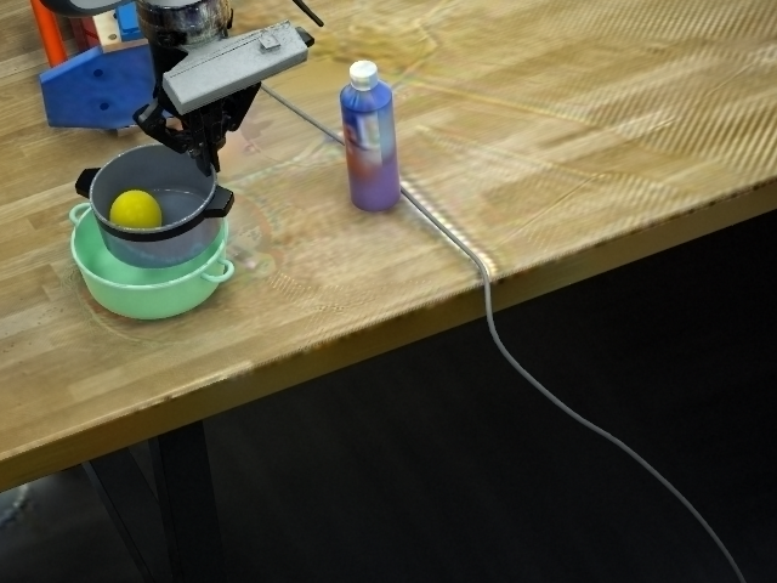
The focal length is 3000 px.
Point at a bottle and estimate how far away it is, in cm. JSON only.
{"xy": [367, 122], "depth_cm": 292.4}
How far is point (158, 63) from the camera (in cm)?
278.6
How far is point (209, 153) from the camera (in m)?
2.88
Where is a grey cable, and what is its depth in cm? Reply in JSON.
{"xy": [716, 539], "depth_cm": 327.9}
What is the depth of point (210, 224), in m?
2.87
